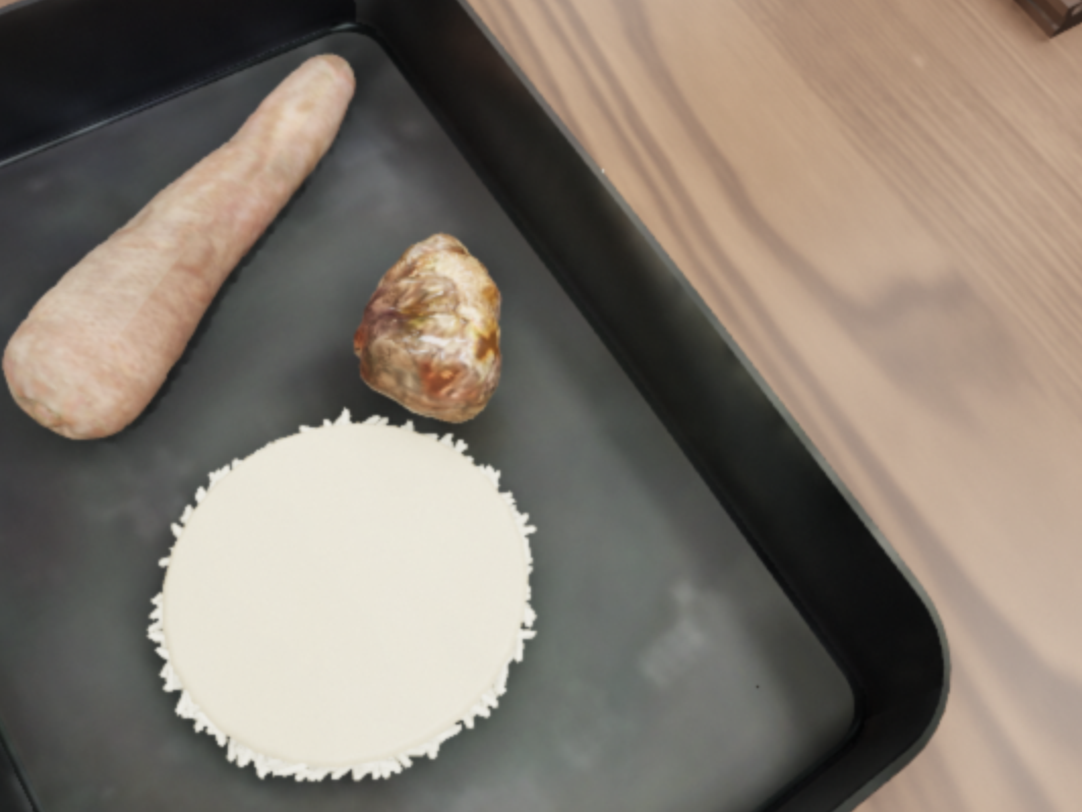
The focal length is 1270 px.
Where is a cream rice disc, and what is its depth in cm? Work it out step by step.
Position in the image: (346, 574)
Opposite edges: (173, 689), (526, 513)
Apparent size = sqrt((526 - 173)^2 + (689 - 513)^2) = 394 px
True size: about 8.8 cm
Depth = focal length * true size / apparent size = 1270 * 8.8 / 394 = 28.4 cm
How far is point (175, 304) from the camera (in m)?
0.307
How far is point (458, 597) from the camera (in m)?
0.298
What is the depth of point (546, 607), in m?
0.309
